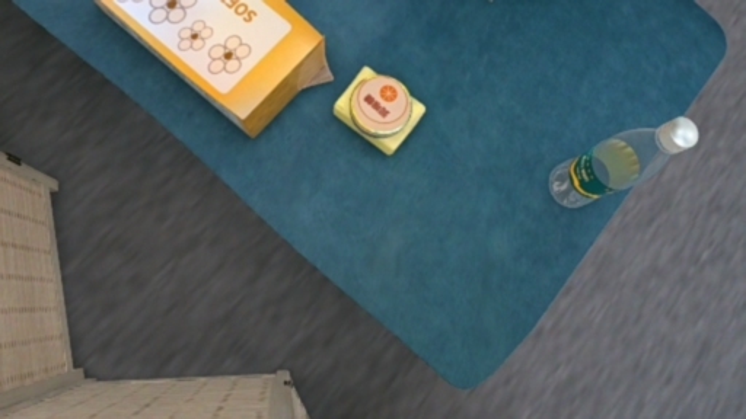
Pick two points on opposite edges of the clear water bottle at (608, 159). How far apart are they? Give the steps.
True span: about 5.8 cm
Endpoints: (601, 142), (620, 190)
Span in pixels = sqrt((620 - 601)^2 + (190 - 142)^2) = 52 px
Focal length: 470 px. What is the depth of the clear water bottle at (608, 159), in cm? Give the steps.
Depth = focal length * true span / span in pixels = 470 * 5.8 / 52 = 52.4 cm
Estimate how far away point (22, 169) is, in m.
1.05
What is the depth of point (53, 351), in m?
1.03
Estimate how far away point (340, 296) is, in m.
1.28
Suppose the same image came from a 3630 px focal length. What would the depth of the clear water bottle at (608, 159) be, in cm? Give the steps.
Depth = focal length * true span / span in pixels = 3630 * 5.8 / 52 = 404.9 cm
